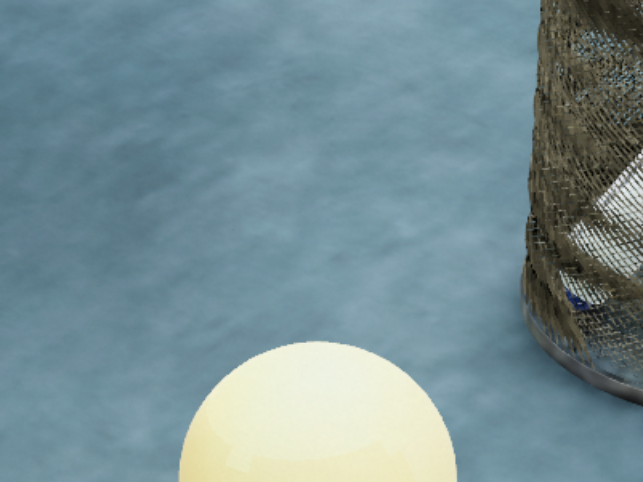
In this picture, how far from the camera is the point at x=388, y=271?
It's 30.4 inches away.
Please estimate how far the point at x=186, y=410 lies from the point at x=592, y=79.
roughly 4.0 inches
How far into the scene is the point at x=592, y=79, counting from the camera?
Approximately 27.8 inches.
